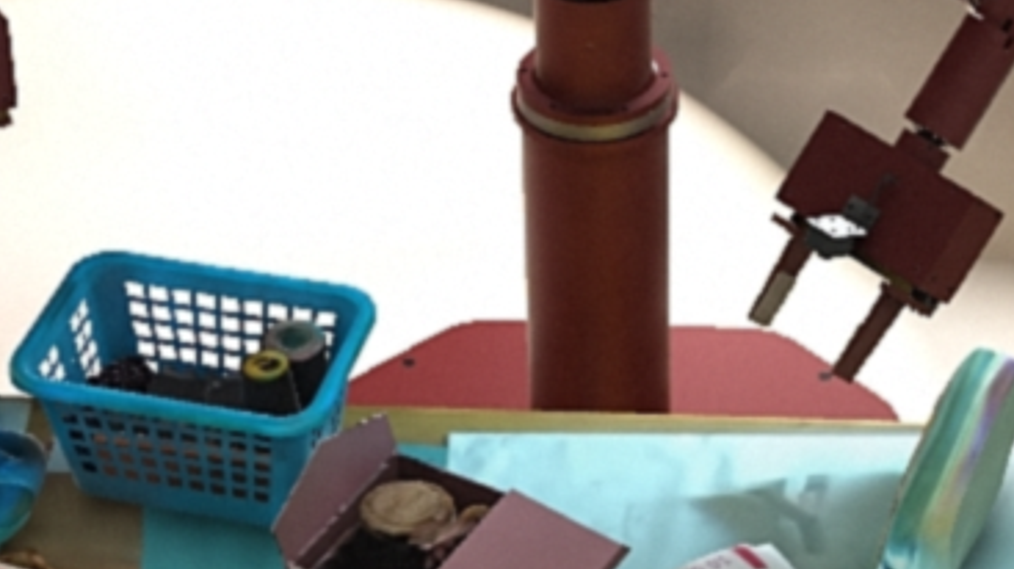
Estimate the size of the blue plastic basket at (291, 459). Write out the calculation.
True size: about 24.5 cm
Edges: (11, 353), (341, 412)
Size in the image = sqrt((341 - 11)^2 + (412 - 353)^2) = 335 px
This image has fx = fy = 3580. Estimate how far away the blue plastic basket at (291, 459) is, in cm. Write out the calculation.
Depth = focal length * true size / size in the image = 3580 * 24.5 / 335 = 261.8 cm
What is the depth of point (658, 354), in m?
3.225
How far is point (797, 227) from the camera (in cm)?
247.6
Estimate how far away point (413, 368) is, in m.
3.563
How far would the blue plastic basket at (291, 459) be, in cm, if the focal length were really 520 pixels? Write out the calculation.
Depth = focal length * true size / size in the image = 520 * 24.5 / 335 = 38.0 cm
